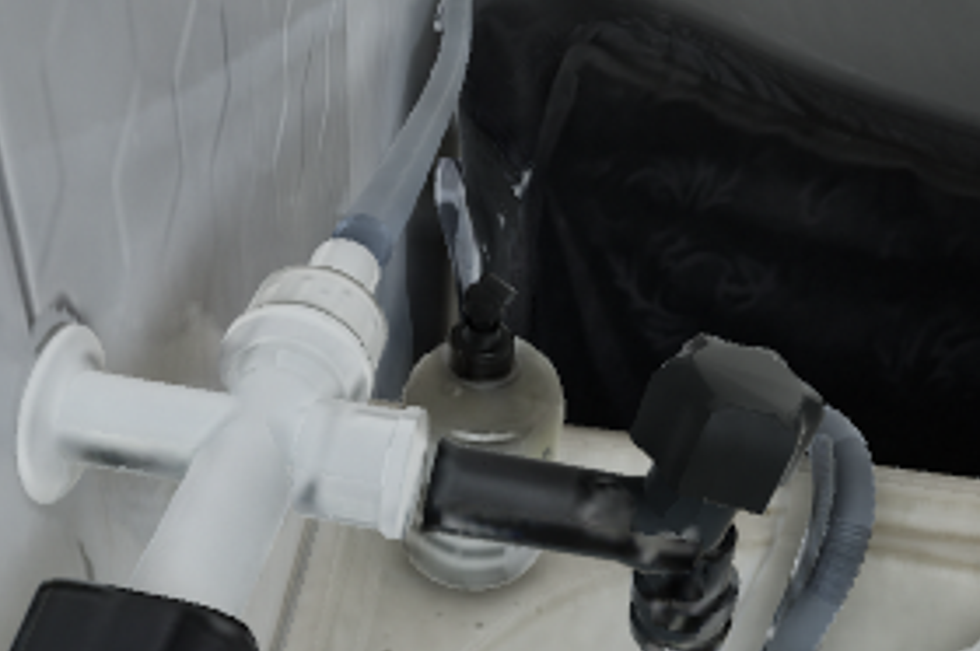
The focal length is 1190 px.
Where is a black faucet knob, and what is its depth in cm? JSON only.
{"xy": [701, 442], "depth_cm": 18.7}
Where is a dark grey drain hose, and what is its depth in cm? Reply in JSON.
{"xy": [848, 463], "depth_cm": 55.9}
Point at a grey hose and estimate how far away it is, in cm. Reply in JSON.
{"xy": [376, 218], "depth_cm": 27.5}
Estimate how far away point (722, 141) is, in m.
0.637
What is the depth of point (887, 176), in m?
0.629
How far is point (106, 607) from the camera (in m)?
0.178
